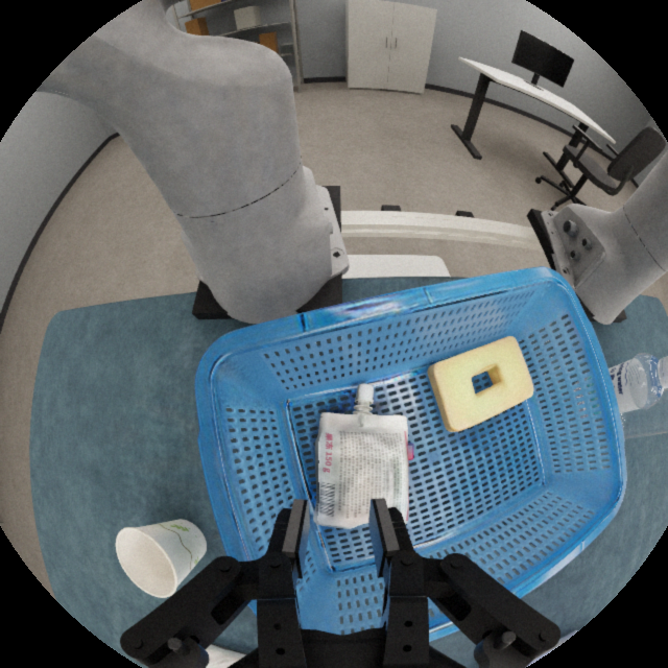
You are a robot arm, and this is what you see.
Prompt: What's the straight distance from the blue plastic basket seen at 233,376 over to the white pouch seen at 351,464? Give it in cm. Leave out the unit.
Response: 12.1

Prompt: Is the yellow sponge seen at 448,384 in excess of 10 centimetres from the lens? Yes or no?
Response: yes

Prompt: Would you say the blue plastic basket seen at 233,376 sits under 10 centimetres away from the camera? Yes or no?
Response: no

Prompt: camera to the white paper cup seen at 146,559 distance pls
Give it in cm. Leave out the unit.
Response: 14.5

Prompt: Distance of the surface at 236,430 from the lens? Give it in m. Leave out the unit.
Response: 0.168

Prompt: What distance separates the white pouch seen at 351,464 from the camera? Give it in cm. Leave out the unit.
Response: 20.6

